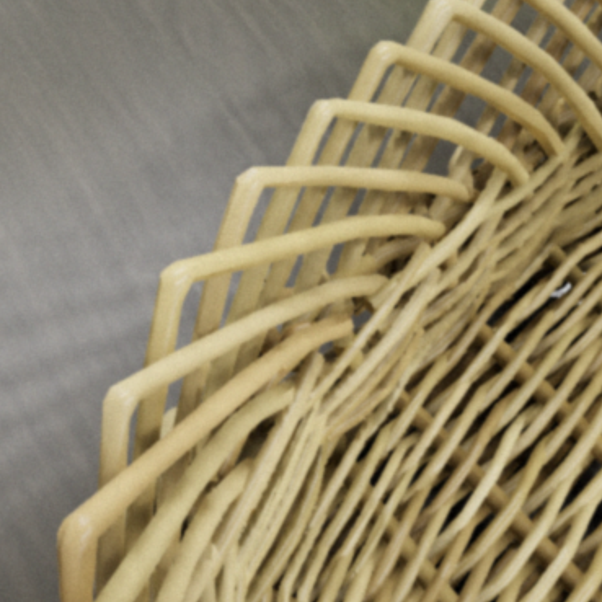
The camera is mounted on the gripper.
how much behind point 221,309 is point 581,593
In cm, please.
Depth difference is 4.9 cm.

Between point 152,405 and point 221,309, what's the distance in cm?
Close to 1.7 cm.

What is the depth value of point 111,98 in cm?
21.2 cm from the camera.

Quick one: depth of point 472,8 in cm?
Approximately 14.3 cm.

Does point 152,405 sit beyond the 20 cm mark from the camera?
no

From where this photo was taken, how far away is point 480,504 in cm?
Maybe 17.1 cm.

